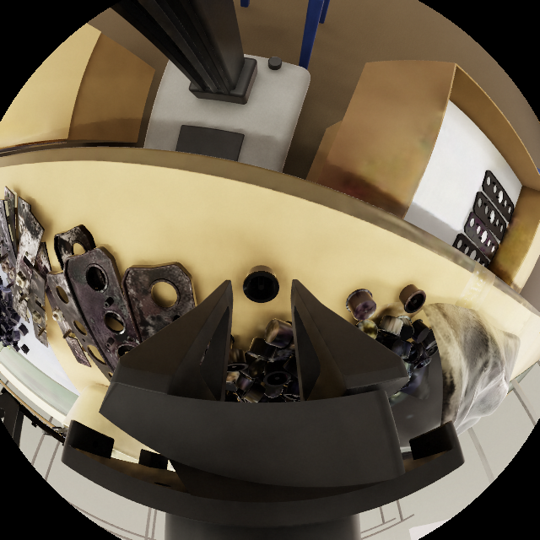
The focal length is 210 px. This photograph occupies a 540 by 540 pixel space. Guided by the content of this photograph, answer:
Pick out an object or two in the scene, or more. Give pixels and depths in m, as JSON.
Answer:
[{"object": "black plate", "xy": [99, 299], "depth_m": 0.119}, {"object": "loose black cap", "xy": [256, 289], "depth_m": 0.128}, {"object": "long dark circuit board", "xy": [38, 316], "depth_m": 0.125}]

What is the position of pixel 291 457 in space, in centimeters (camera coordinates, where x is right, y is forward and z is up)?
(0.4, 3.0, -3.6)

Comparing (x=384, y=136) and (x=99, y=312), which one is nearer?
(x=99, y=312)

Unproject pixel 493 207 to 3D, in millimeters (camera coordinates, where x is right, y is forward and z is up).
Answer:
(479, 258, 135)

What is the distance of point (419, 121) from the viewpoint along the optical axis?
0.166 metres

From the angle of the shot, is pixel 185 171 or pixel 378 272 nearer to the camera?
pixel 185 171

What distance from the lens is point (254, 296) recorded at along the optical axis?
0.122 metres

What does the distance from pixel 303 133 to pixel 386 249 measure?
0.767 m

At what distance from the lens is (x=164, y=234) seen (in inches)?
4.43

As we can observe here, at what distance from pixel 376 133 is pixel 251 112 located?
0.433 m

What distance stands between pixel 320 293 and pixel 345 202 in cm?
6.0

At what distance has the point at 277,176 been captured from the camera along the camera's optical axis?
0.103 meters

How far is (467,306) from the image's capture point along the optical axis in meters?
0.154

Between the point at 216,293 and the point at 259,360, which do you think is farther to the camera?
the point at 259,360

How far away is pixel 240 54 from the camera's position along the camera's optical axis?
295mm

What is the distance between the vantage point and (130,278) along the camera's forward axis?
0.118 meters

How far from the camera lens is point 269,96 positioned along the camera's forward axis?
0.470 meters

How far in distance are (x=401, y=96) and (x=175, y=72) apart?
2.103 feet
